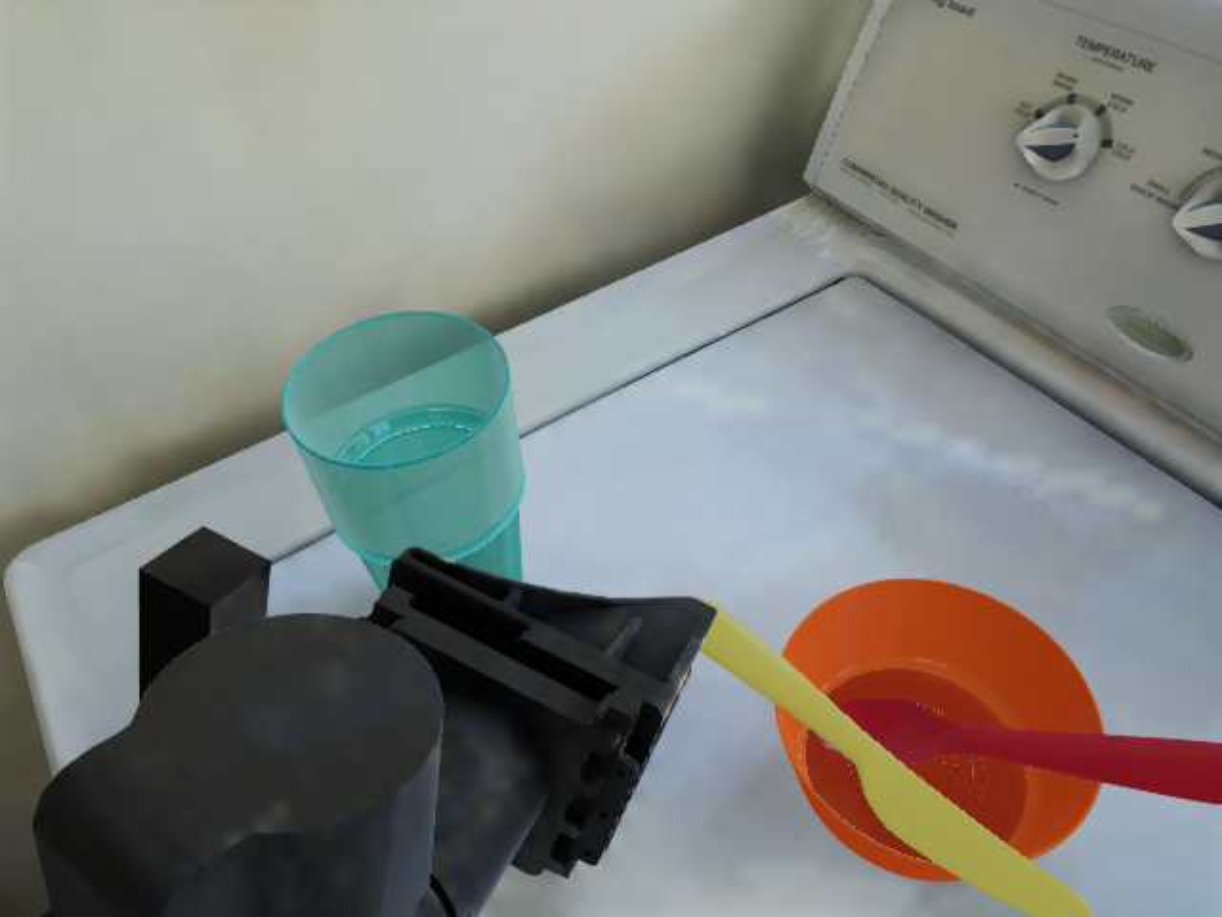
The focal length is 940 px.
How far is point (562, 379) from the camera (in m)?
0.560
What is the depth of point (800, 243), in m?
0.633
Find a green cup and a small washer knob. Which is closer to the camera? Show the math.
Green cup: at (432, 469), depth ≈ 33.4 cm
Small washer knob: at (1062, 146), depth ≈ 50.0 cm
Compare the depths: 33.4 < 50.0
Answer: green cup
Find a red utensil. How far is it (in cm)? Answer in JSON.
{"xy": [909, 730], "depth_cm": 38.2}
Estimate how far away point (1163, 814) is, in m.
0.367
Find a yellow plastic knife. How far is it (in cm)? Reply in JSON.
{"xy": [1028, 893], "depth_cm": 30.5}
